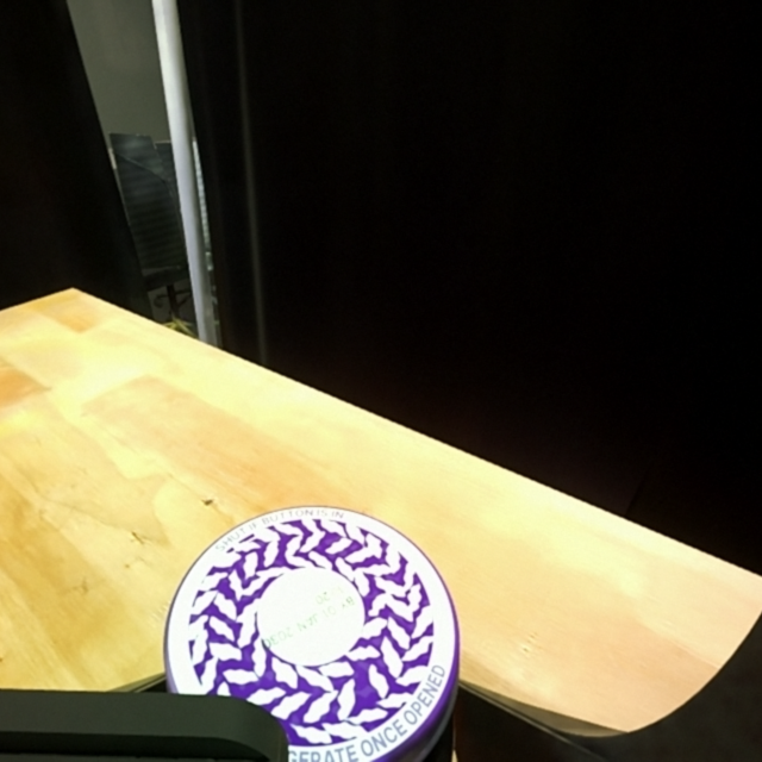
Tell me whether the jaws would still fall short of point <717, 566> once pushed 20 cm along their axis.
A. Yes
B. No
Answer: B. No
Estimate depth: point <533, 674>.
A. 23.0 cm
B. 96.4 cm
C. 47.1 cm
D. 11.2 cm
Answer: A. 23.0 cm
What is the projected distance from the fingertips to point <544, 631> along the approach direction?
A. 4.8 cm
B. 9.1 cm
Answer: B. 9.1 cm
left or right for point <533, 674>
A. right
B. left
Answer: A. right
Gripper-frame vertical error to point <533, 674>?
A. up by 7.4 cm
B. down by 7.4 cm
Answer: B. down by 7.4 cm
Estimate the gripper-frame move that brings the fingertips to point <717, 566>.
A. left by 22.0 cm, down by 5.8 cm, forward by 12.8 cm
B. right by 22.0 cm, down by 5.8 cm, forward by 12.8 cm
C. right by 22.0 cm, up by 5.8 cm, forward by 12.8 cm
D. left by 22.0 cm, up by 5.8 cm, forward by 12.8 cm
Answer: B. right by 22.0 cm, down by 5.8 cm, forward by 12.8 cm
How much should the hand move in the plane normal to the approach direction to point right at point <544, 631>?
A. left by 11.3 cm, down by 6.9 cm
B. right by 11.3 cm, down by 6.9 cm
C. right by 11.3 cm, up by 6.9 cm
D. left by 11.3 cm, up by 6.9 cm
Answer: B. right by 11.3 cm, down by 6.9 cm
